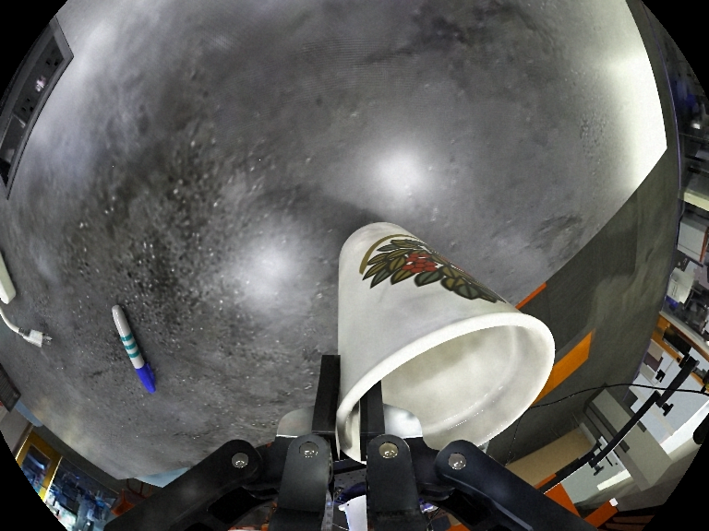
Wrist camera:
> The point at x=300, y=406 — depth (centimetres)? Tell me briefly.
About 32.5 centimetres from the camera.
> Quick one: depth of the point at x=296, y=193 (centimetres)? Tell me briefly.
Somewhere near 21.6 centimetres.
> Which is closer to where the photo was taken from, the point at x=622, y=203 or the point at x=397, y=309? Answer in a sentence.
That would be the point at x=397, y=309.
